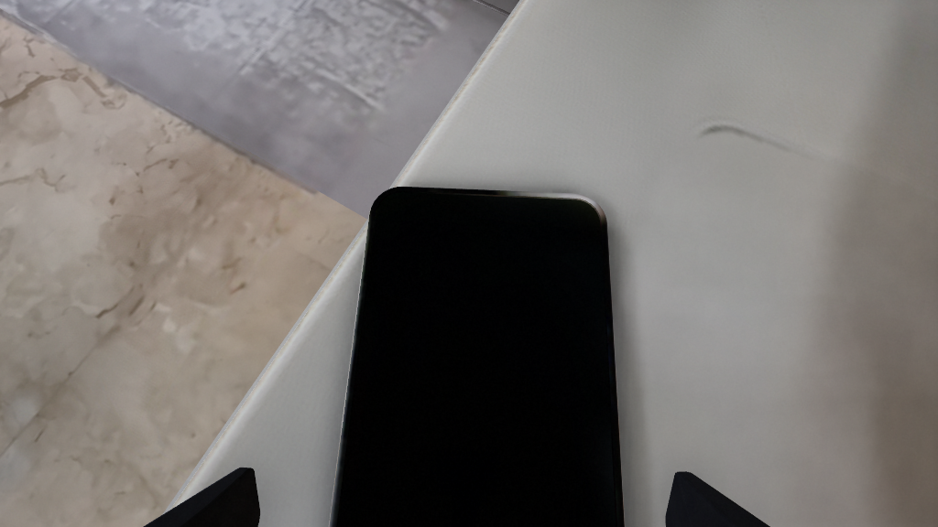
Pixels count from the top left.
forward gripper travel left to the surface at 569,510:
21 mm
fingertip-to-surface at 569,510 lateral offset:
28 mm to the right
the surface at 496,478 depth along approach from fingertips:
26 mm
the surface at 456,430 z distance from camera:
144 mm
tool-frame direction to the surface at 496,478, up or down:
down
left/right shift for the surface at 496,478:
8 mm to the right
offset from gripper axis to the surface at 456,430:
3 mm to the left and 11 mm down
